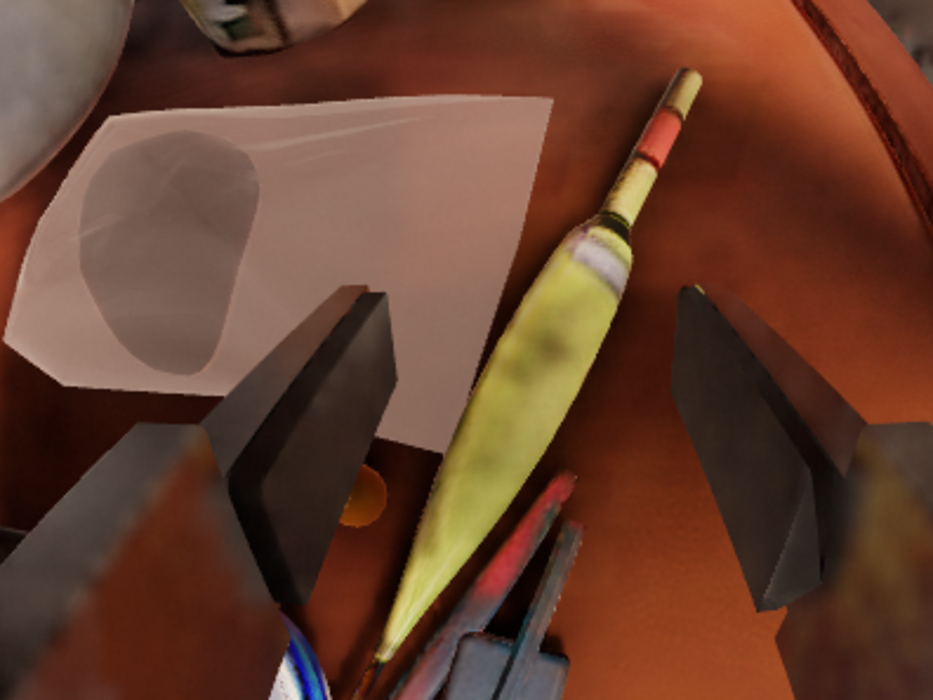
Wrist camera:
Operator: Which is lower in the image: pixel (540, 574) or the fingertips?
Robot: In the image, pixel (540, 574) appears lower than the fingertips.
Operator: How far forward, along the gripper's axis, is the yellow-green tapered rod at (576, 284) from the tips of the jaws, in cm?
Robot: Approx. 2.1 centimeters.
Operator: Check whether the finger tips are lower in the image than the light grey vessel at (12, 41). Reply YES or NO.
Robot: YES.
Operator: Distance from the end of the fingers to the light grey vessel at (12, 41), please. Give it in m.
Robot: 0.157 meters, roughly.
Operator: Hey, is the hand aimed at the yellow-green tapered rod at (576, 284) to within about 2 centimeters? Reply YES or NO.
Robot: YES
